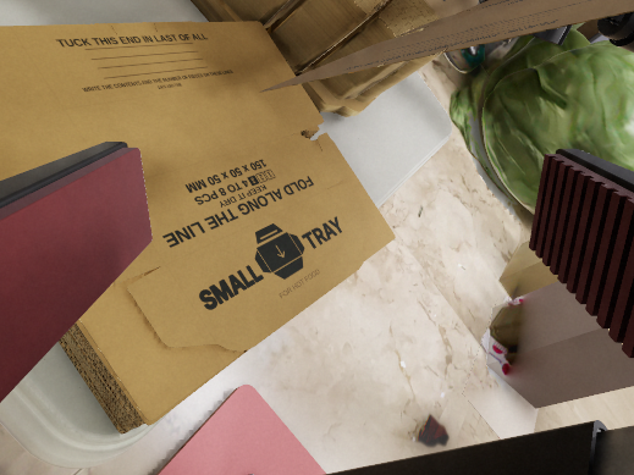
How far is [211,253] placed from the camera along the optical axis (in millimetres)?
302

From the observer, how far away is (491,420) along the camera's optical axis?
1.659 meters

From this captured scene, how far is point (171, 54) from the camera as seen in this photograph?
35.5 cm

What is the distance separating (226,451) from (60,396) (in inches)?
33.77

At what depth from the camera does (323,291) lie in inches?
13.54

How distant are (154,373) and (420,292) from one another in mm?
1549

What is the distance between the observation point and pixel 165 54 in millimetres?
351

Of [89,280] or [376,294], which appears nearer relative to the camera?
[89,280]

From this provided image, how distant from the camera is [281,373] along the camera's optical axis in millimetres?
1239

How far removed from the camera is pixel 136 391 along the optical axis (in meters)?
0.243

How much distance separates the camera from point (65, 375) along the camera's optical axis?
26.3 cm

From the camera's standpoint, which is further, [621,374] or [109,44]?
[621,374]

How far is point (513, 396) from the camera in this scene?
1.800 m

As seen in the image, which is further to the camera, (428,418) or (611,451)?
(428,418)

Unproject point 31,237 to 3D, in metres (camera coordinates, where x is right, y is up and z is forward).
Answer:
(-0.039, 0.000, 0.071)

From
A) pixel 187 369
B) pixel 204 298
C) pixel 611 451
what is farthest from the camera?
pixel 611 451

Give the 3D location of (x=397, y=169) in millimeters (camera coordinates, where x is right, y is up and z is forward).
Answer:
(89, 75, 550)

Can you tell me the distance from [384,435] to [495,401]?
0.578 metres

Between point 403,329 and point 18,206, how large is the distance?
1582 mm

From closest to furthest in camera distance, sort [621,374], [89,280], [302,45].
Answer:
1. [89,280]
2. [302,45]
3. [621,374]

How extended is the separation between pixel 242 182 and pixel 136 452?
818 mm

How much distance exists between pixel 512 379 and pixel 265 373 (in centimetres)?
103.2

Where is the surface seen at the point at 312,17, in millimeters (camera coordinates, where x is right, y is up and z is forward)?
(-3, 183, 426)
